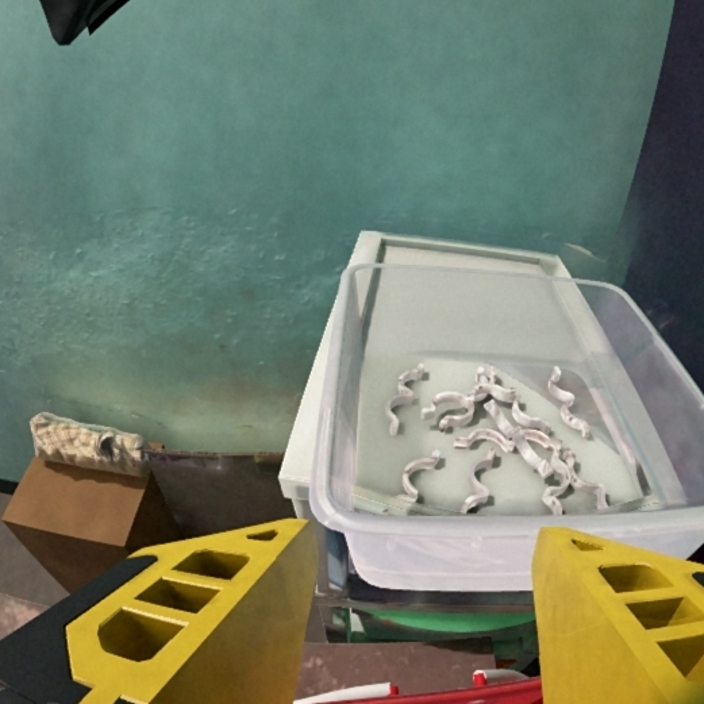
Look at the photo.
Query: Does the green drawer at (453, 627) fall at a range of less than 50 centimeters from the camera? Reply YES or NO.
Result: YES
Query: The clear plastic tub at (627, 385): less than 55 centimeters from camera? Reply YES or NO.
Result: YES
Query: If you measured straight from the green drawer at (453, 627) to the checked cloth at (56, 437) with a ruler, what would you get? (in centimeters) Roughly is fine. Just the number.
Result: 82
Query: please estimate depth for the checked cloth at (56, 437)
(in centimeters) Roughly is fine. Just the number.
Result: 78
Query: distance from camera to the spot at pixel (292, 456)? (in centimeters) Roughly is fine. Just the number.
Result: 28
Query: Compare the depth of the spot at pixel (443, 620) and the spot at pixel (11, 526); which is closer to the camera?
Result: spot at pixel (443, 620)
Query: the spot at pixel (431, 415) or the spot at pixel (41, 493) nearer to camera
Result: spot at pixel (431, 415)
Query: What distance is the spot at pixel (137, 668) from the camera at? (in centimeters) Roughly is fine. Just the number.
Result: 4
